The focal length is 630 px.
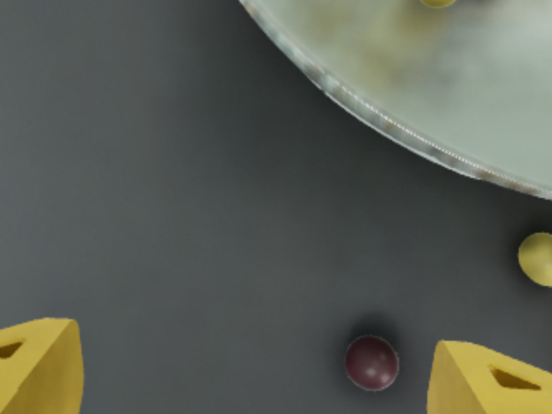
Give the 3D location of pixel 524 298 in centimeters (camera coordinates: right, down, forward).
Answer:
(7.3, 2.5, 20.0)

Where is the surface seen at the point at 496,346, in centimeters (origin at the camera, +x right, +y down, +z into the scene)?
(6.4, 3.9, 19.8)

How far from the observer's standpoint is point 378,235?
199 millimetres

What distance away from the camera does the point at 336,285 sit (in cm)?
19.8

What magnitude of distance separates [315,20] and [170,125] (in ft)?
0.19

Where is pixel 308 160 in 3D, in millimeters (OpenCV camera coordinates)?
(10, -16, 201)

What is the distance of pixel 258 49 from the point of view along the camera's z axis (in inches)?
7.99

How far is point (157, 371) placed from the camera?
0.636 ft

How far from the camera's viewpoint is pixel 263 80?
20.2 centimetres

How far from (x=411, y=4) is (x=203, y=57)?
71mm

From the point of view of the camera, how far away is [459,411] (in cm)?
8.3

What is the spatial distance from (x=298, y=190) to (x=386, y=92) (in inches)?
1.81

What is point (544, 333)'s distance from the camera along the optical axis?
199 millimetres

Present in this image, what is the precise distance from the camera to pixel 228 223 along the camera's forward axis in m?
0.20

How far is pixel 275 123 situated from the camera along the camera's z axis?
201 mm
